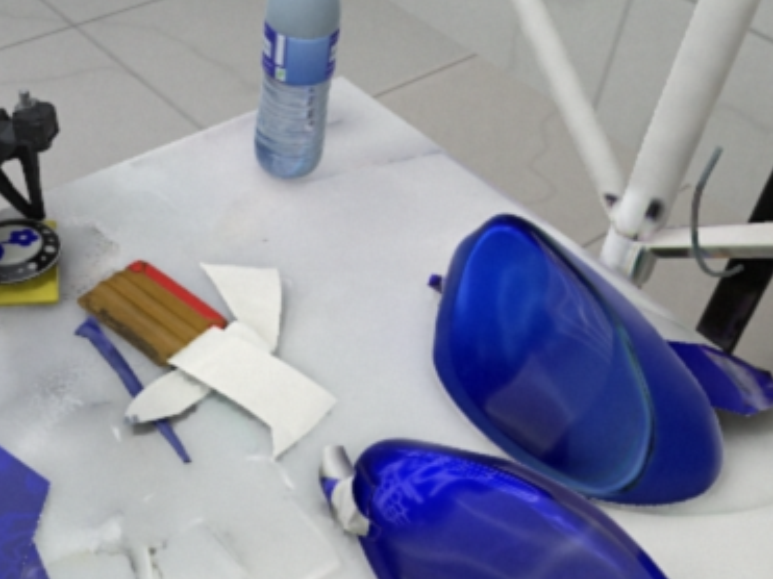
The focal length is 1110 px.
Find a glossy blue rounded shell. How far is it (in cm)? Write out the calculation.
Pixel: (546, 348)
Edge pixels: (429, 282), (722, 466)
Size in the image = sqrt((722 - 429)^2 + (466 - 282)^2) = 346 px
Actual size: about 26.2 cm
Distance from the camera = focal length * actual size / size in the image = 1110 * 26.2 / 346 = 84.1 cm
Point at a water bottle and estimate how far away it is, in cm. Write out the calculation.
Pixel: (298, 76)
Edge pixels: (260, 62), (333, 70)
Size in the image = sqrt((333 - 260)^2 + (70 - 62)^2) = 73 px
Actual size: about 6.2 cm
Distance from the camera = focal length * actual size / size in the image = 1110 * 6.2 / 73 = 94.3 cm
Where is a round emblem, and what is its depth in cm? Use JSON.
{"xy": [28, 261], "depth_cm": 88.8}
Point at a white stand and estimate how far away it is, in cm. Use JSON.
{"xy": [719, 30], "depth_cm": 85.0}
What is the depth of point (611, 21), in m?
2.281
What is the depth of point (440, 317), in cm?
86.8
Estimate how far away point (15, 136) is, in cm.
80.7
